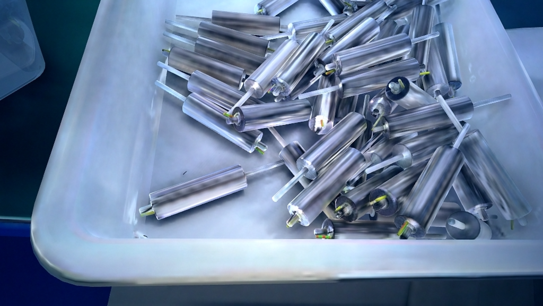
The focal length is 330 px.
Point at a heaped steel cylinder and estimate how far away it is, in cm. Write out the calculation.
Location: (309, 169)
Edge pixels: (309, 148), (326, 166)
Apparent span = sqrt((326 - 309)^2 + (166 - 148)^2) = 25 px
Actual span: about 1.4 cm
Distance from the camera = focal length * actual span / apparent span = 330 * 1.4 / 25 = 18.5 cm
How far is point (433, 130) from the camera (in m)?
0.191
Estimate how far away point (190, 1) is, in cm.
26.2
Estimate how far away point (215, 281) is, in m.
0.120
